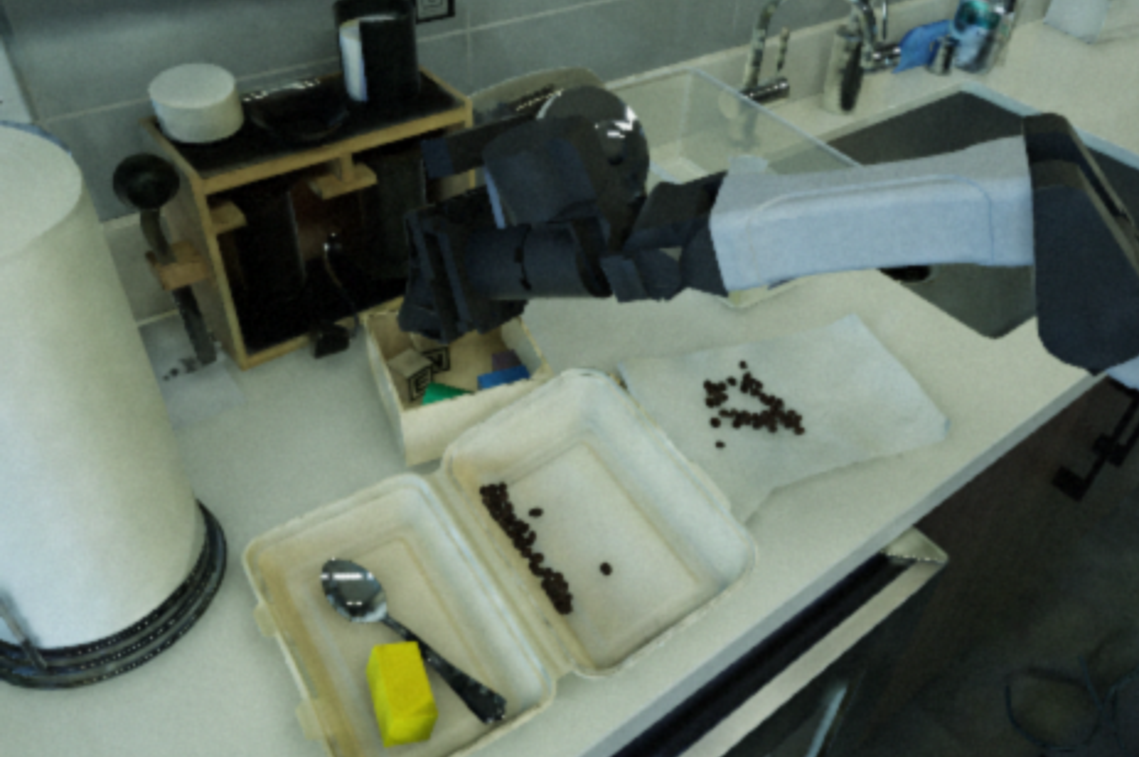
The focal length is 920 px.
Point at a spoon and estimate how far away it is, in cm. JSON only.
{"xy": [485, 704], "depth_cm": 59.7}
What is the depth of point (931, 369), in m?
0.906
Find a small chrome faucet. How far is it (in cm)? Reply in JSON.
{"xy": [776, 94], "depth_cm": 119.8}
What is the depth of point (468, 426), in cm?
76.0
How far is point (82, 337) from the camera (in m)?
0.477
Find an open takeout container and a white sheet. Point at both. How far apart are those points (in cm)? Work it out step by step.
Open takeout container: pixel (643, 529), depth: about 70.0 cm
White sheet: pixel (842, 374), depth: about 88.9 cm
Gap across the image: about 22.6 cm
Depth gap = 88.9 - 70.0 = 18.9 cm
Straight-line distance = sqrt(gap across the image^2 + depth gap^2) = sqrt(22.6^2 + 18.9^2) = 29.5 cm
